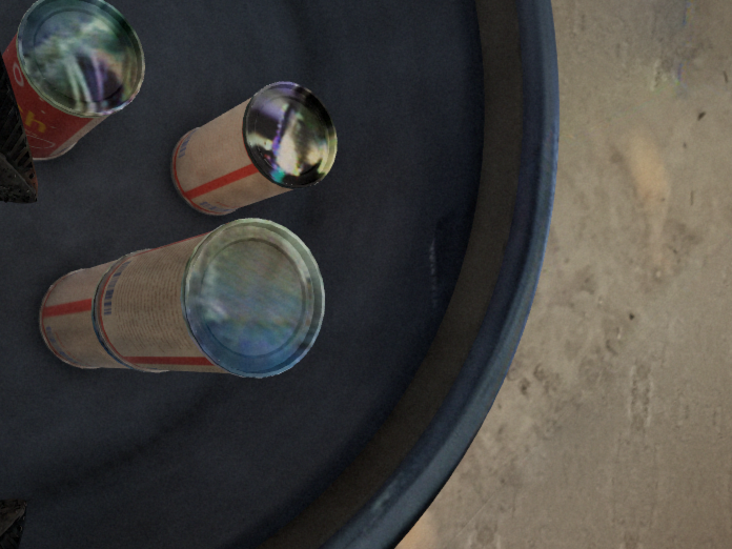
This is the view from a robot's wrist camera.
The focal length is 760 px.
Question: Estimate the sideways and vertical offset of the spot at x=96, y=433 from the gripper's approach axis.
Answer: 5.4 cm left and 4.2 cm down

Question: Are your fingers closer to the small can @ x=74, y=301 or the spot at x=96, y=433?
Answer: small can @ x=74, y=301

